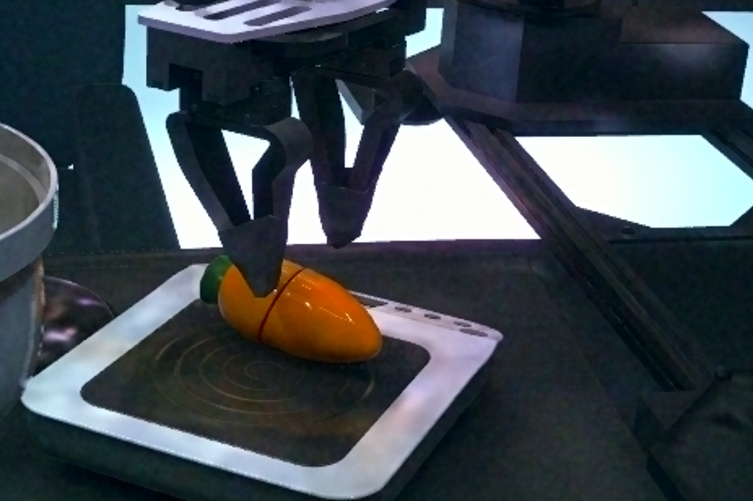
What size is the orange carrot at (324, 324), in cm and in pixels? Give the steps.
True span ~ 4.7 cm
Edges: (276, 300), (378, 351)
Span in the image = sqrt((378 - 276)**2 + (351 - 300)**2) = 114 px
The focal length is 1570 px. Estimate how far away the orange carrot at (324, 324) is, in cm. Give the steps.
Depth = focal length * true span / span in the image = 1570 * 4.7 / 114 = 64.7 cm
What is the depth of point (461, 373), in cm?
65.8
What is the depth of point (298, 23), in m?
0.57
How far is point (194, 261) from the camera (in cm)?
82.0
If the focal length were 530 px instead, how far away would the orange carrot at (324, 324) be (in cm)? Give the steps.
Depth = focal length * true span / span in the image = 530 * 4.7 / 114 = 21.9 cm
